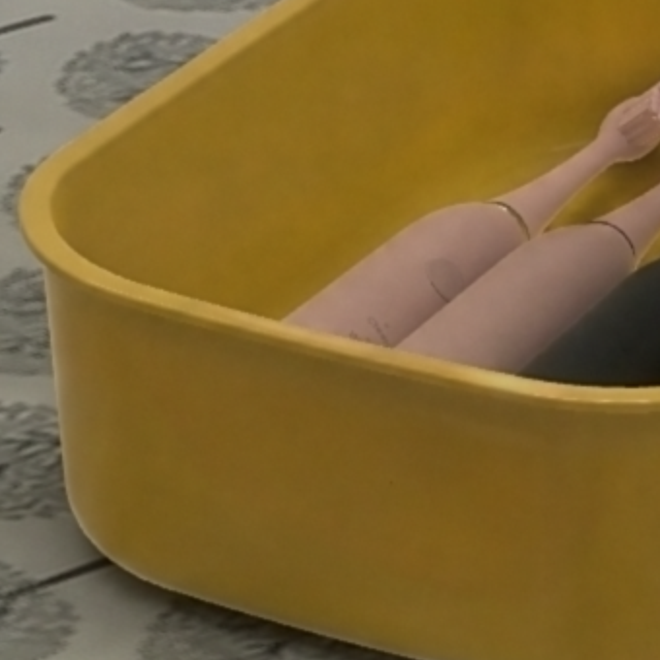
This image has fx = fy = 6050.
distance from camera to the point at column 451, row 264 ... 116.2 centimeters.
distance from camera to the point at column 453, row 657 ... 105.6 centimeters.
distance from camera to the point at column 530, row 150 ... 125.4 centimeters.
